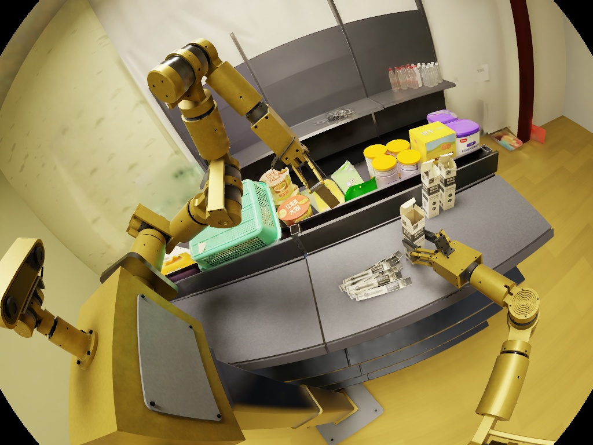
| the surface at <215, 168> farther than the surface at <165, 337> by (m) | 0.111 |
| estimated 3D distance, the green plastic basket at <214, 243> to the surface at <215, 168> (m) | 0.440 |
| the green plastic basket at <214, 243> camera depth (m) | 0.822 |
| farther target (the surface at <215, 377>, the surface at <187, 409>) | surface at <215, 377> |
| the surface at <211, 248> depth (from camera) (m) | 0.816 |
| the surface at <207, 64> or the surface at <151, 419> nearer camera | surface at <151, 419> |
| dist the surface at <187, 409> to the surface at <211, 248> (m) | 0.622 |
